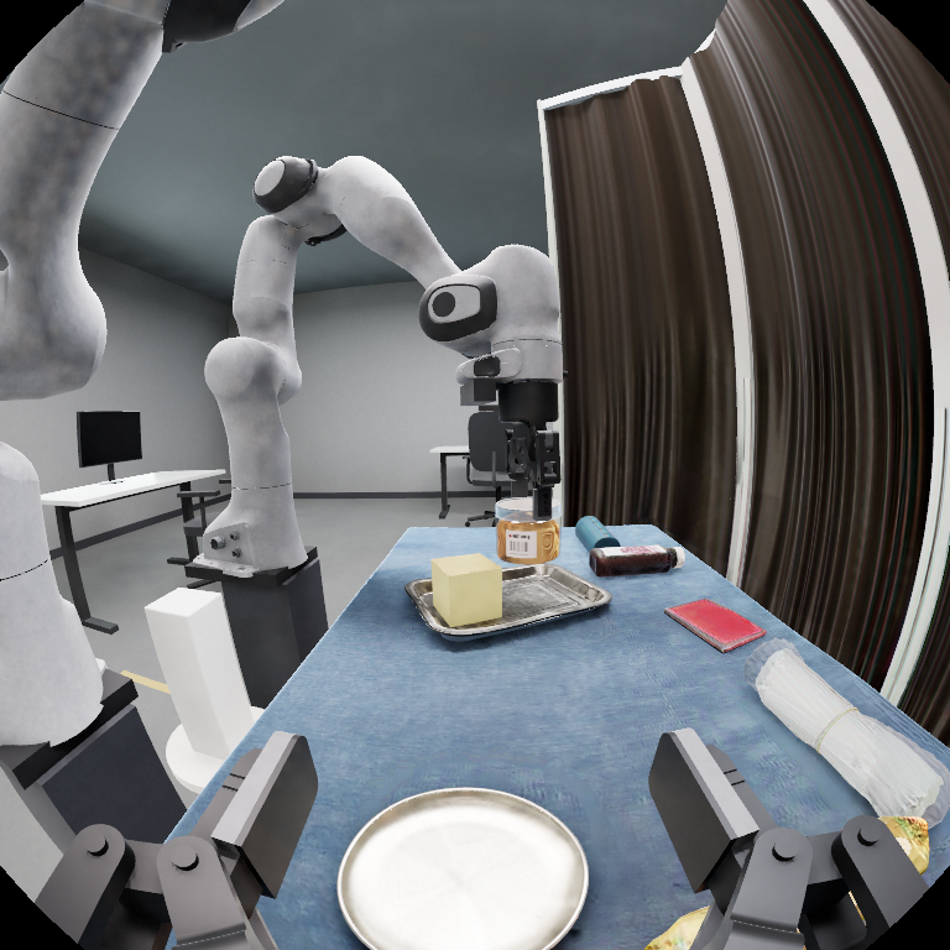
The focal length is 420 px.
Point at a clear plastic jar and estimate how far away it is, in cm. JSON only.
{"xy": [547, 542], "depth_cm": 49.9}
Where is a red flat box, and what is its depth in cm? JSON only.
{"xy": [740, 631], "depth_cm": 40.7}
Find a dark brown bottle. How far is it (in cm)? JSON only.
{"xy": [642, 564], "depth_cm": 63.2}
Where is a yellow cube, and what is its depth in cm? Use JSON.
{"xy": [458, 575], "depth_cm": 48.7}
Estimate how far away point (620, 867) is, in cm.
15.8
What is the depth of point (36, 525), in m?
0.21
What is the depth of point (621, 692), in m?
0.34
